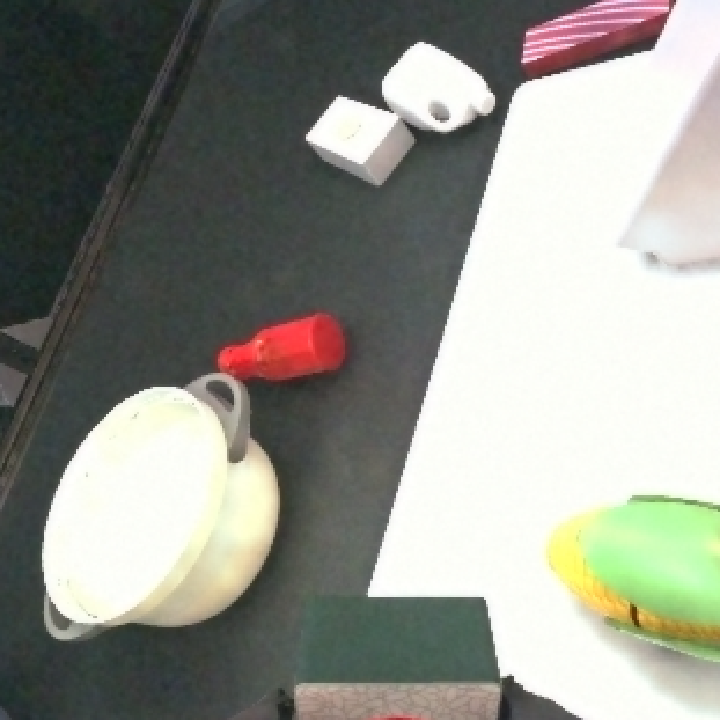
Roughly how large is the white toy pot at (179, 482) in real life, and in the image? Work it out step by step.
Actual size: about 12.0 cm
Opposite edges: (138, 394), (172, 627)
Size in pixels = sqrt((172 - 138)^2 + (627 - 394)^2) = 235 px
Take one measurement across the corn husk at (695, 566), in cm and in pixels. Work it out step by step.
Actual size: about 3.3 cm
Opposite edges: (684, 622), (707, 507)
Size in pixels = sqrt((707 - 684)^2 + (622 - 507)^2) = 117 px
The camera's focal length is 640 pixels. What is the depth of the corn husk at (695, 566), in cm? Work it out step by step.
Distance from the camera = focal length * actual size / size in pixels = 640 * 3.3 / 117 = 18.1 cm
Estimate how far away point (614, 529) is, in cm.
19.0
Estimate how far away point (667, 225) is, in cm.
23.5
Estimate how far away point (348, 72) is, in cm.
46.4
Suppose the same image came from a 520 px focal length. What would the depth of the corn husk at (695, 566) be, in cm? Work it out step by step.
Distance from the camera = focal length * actual size / size in pixels = 520 * 3.3 / 117 = 14.7 cm
